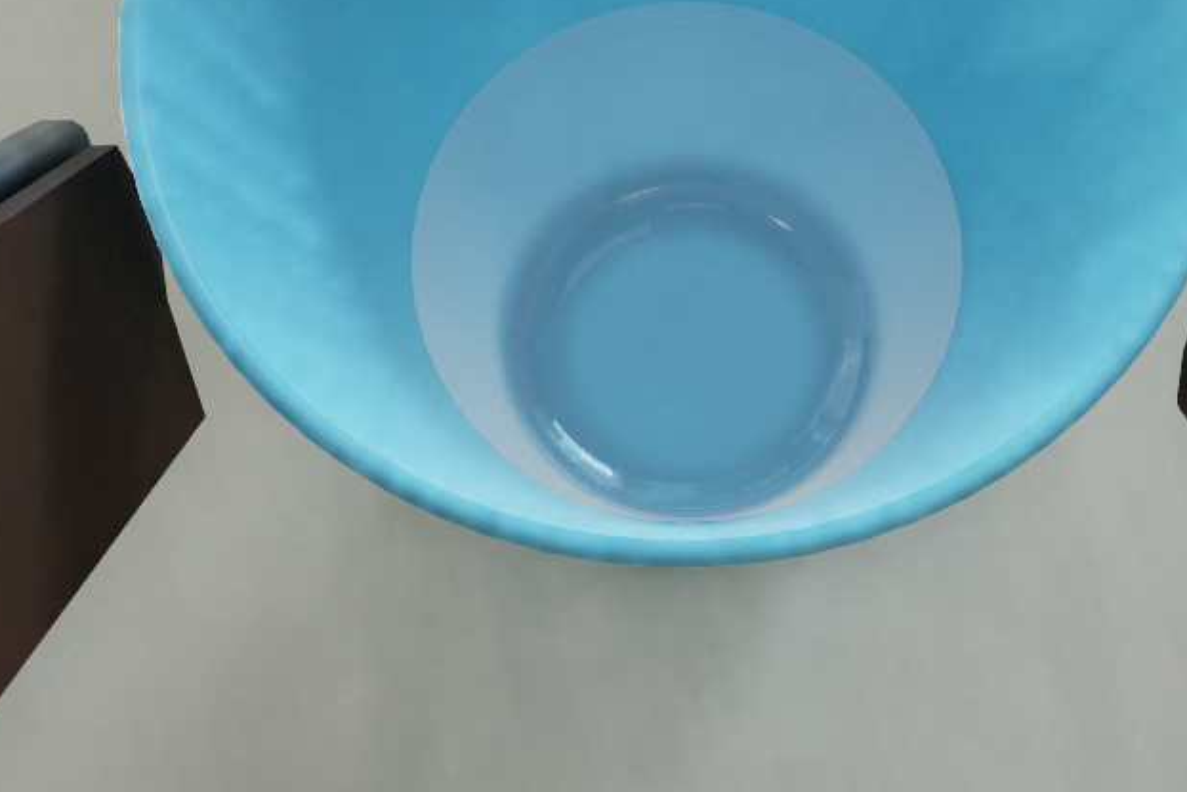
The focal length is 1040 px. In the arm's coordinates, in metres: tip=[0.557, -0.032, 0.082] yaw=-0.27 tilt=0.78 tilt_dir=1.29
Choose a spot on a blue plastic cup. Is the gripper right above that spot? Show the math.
Blue plastic cup: at (844, 31)
Going straight down, the gripper lands at: (688, 359)
Gap right in the image ~ 0.018 m
Gap up in the image ~ 0.037 m
Image right, in the arm's axes = (cos(yaw), sin(yaw)) = (cos(-0.27), sin(-0.27)) = (0.964, -0.267)
Image up, in the arm's axes = (-sin(yaw), cos(yaw)) = (0.267, 0.964)
Move = gap right * image right + gap up * image up = 0.018 * (0.964, -0.267) + 0.037 * (0.267, 0.964) = (0.027, 0.031) m
Goal = tip + move = (0.557, -0.032) + (0.027, 0.031) = (0.584, -0.001) m
Length of the move = sqrt(0.027**2 + 0.031**2) = 0.041 m
Lined up (within 0.02 m)? 0.041 >= 0.02, so no
